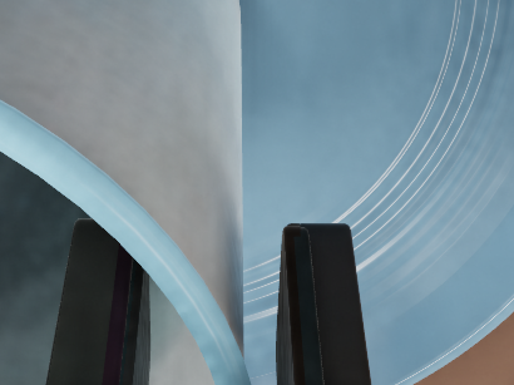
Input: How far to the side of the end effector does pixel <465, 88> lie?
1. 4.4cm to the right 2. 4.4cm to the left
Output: 1. 4.4cm to the right
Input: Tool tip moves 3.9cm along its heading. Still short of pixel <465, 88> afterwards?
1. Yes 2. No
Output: 1. Yes
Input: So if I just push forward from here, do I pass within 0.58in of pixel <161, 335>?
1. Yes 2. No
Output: 2. No
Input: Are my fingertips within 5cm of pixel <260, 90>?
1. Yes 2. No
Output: 2. No
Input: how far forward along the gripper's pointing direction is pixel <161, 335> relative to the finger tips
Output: 1.9cm
